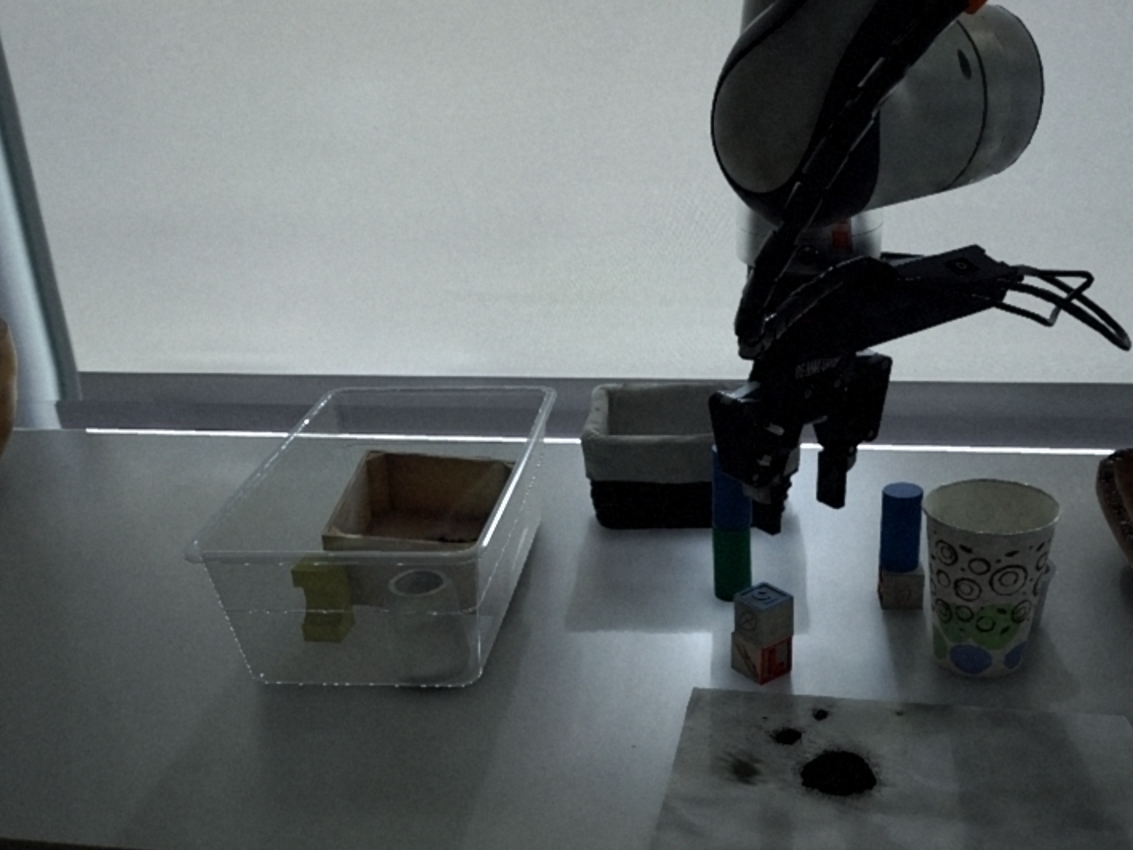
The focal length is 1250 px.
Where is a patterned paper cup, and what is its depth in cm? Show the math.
Position in the image: (999, 572)
Edge pixels: (992, 479), (992, 677)
Span in the image = 677 - 479 = 198 px
Physical span ≈ 13.4 cm
Distance from the camera = focal length * physical span / span in the image = 1250 * 13.4 / 198 = 84.6 cm
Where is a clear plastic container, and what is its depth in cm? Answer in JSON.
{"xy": [301, 599], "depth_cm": 82.3}
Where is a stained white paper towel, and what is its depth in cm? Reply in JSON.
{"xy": [968, 775], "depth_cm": 74.4}
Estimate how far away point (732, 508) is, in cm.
91.5
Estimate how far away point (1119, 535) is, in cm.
91.9
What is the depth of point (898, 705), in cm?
81.4
